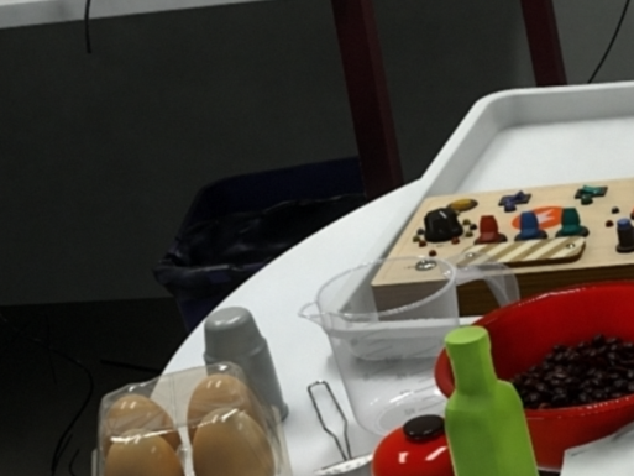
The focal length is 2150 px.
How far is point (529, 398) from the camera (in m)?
1.199
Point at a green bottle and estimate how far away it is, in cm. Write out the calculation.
Position in the image: (473, 445)
Endpoints: (449, 453), (530, 435)
Apparent size = sqrt((530 - 449)^2 + (453 - 435)^2) = 83 px
Real size: about 4.3 cm
Depth = focal length * real size / apparent size = 2150 * 4.3 / 83 = 111.4 cm
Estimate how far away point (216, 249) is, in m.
2.745
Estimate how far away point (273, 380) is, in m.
1.284
